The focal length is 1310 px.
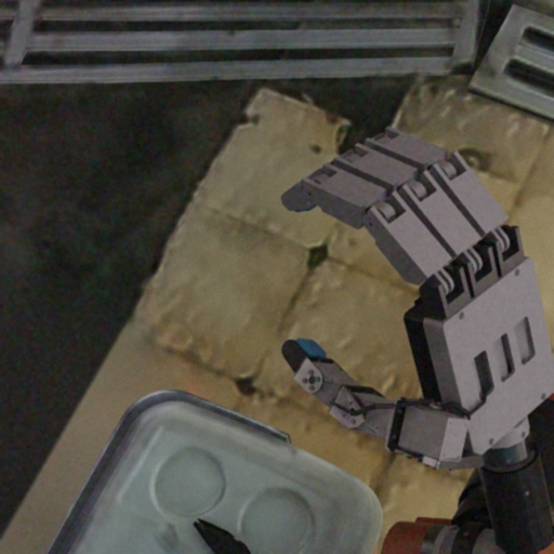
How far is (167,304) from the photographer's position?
2507 mm

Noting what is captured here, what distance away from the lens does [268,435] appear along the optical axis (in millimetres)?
1340

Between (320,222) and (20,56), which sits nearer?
(320,222)

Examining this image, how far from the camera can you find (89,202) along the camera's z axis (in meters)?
2.615

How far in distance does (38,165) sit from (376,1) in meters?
0.784

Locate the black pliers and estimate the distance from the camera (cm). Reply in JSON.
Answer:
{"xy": [211, 538], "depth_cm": 128.3}

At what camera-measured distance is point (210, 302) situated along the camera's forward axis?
8.207 feet

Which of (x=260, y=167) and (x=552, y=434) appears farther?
(x=260, y=167)

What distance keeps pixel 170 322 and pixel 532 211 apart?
72.8 centimetres

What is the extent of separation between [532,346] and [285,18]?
1897 millimetres

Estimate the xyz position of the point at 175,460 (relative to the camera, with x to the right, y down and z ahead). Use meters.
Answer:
(-0.103, 0.187, 1.334)

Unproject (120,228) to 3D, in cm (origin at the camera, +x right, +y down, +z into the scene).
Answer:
(-30.8, -9.5, 258.5)

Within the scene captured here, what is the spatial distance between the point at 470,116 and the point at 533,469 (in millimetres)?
1735

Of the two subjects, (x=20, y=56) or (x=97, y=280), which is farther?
(x=20, y=56)

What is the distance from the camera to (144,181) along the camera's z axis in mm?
2625

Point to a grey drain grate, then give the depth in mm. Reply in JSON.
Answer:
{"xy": [9, 54], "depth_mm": 2748}

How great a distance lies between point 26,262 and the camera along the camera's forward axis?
2571 millimetres

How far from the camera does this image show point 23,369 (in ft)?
8.123

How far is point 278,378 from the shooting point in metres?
2.426
